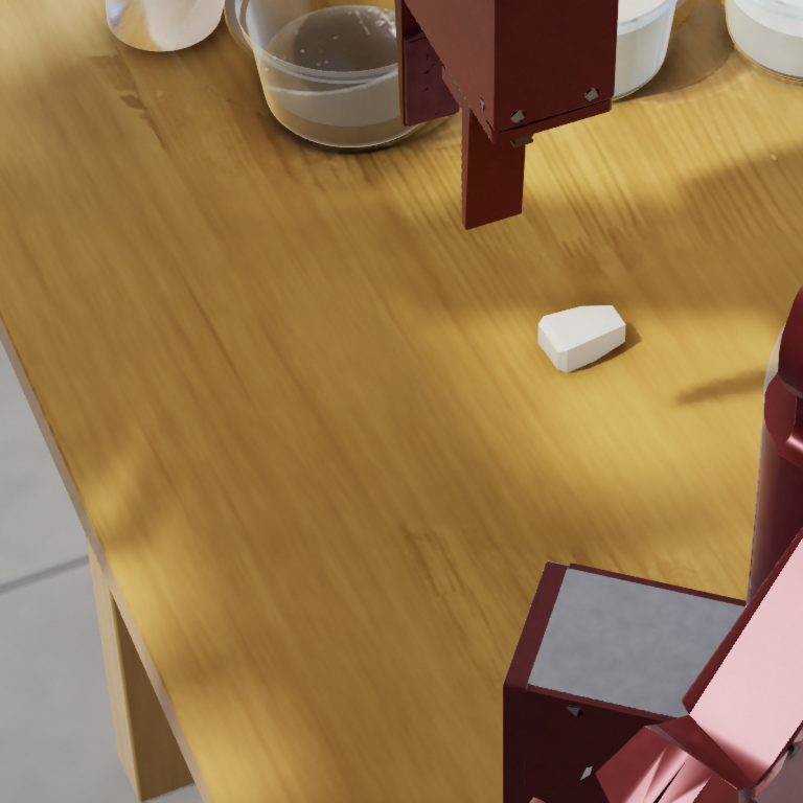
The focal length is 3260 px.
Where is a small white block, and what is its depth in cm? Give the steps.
Position in the image: (595, 331)
Endpoints: (542, 350), (620, 316)
Size in pixels = √((620 - 542)² + (350 - 316)²) = 85 px
Physical size ≈ 3.4 cm
Depth = focal length × physical size / size in pixels = 3260 × 3.4 / 85 = 130.4 cm
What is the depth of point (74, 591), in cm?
185.8
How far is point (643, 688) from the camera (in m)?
0.827
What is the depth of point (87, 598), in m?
1.854
